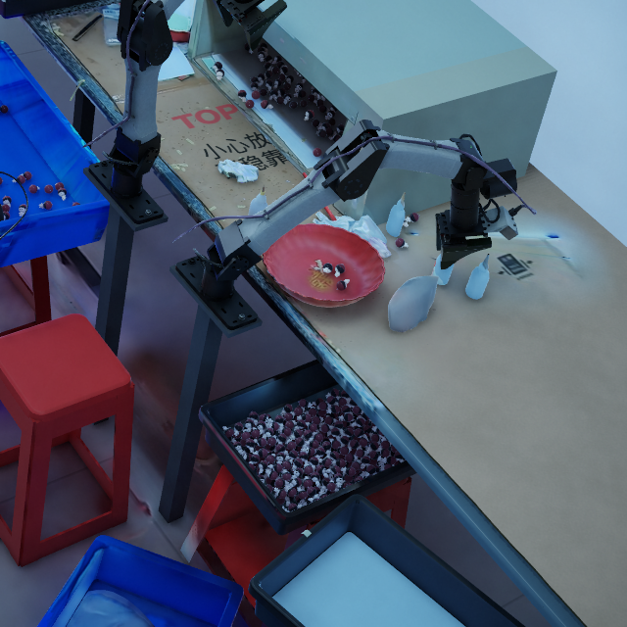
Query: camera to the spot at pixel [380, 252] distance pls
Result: 2.78 m
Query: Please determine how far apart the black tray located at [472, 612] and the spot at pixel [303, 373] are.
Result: 0.62 m
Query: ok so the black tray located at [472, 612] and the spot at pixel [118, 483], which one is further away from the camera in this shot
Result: the spot at pixel [118, 483]
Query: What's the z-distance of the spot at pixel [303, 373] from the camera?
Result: 2.74 m
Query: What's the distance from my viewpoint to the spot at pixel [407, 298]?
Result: 2.61 m
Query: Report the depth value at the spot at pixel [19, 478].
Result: 2.76 m
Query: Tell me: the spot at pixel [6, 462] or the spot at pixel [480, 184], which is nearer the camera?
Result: the spot at pixel [480, 184]
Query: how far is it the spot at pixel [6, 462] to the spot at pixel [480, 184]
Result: 1.32 m
